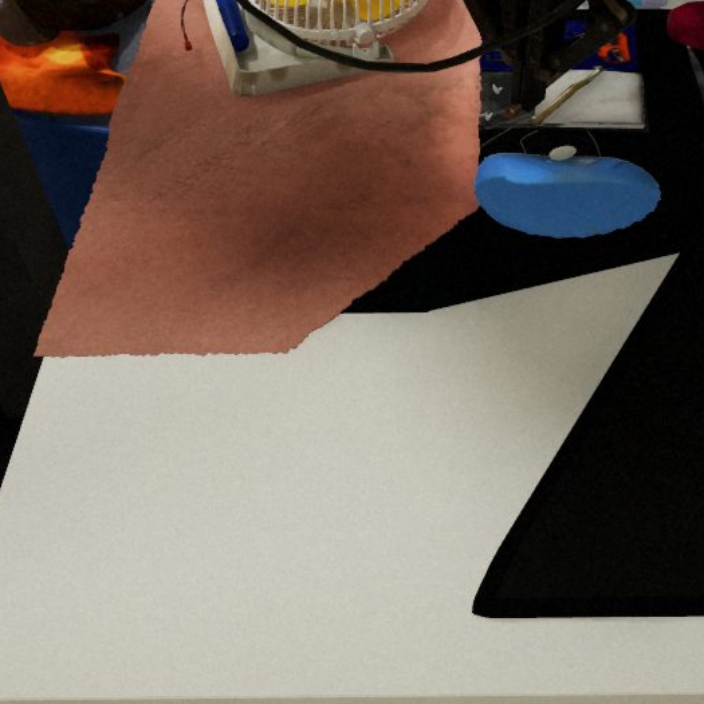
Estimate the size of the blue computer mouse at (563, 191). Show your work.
Physical span ≈ 13.0 cm
Opposite edges: (474, 196), (658, 187)
Span in the image = √((658 - 474)² + (196 - 187)²) = 184 px
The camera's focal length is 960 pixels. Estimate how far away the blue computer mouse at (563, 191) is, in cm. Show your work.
Depth = focal length × physical span / span in the image = 960 × 13.0 / 184 = 67.8 cm
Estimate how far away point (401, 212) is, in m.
0.68
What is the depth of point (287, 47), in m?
0.80
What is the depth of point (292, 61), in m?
0.80
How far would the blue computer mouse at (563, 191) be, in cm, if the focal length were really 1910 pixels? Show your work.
Depth = focal length × physical span / span in the image = 1910 × 13.0 / 184 = 134.9 cm
